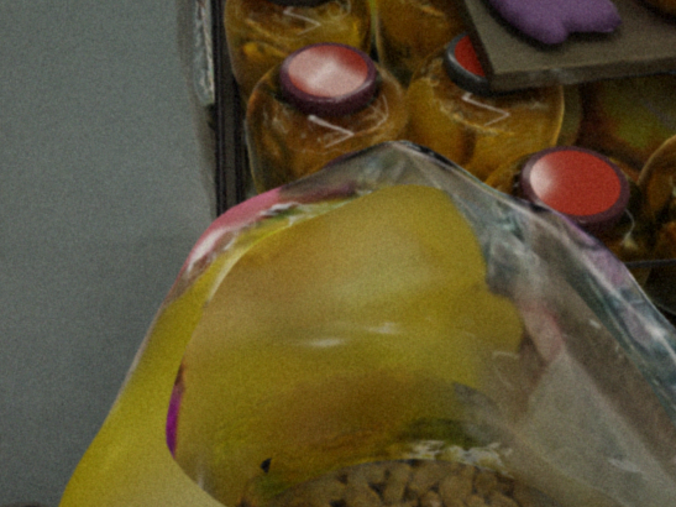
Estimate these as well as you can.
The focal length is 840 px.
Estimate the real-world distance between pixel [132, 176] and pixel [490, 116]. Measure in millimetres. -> Close to 1203 millimetres.
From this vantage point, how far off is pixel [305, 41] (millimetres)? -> It's 703 millimetres away.
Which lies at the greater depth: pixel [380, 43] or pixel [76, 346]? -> My answer is pixel [76, 346].
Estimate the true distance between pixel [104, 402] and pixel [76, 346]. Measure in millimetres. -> ~128 millimetres
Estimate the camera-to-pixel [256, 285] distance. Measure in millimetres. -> 335 millimetres or so.
